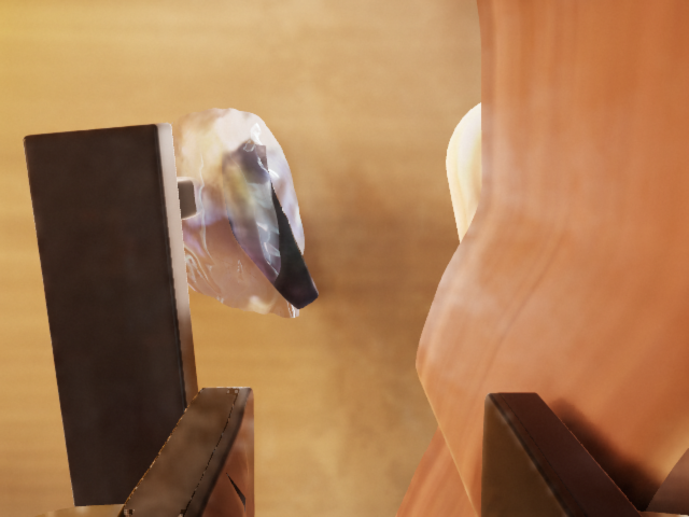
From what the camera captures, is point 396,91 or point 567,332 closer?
point 567,332

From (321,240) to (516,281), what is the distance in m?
0.349

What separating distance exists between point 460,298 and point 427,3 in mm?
346

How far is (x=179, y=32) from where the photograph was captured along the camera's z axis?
0.432 metres

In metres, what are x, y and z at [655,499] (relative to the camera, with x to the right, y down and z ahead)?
(0.033, 0.026, 0.067)

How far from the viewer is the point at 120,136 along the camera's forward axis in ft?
1.129

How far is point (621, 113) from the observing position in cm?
9.0

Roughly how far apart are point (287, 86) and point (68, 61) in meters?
0.153

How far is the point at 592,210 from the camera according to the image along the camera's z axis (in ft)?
0.325

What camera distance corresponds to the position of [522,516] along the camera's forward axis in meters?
0.068

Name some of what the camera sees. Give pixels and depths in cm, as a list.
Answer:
- crumpled plastic bag (253,210): 40.3 cm

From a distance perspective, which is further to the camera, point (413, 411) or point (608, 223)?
point (413, 411)

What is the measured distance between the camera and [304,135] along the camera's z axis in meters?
0.447

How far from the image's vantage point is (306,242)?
1.519 ft

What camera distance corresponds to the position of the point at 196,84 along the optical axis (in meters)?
0.439

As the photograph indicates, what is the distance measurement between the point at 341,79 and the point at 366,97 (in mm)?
21

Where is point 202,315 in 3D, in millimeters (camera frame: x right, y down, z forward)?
(-107, 43, 472)
